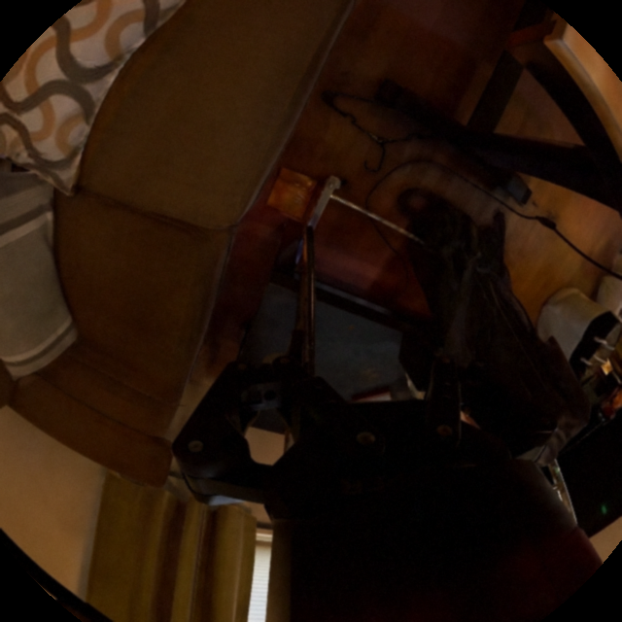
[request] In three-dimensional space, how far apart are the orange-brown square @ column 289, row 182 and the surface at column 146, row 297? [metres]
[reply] 0.539
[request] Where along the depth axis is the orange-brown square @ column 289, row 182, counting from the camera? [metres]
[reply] 0.761
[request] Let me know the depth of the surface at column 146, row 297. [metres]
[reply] 0.497
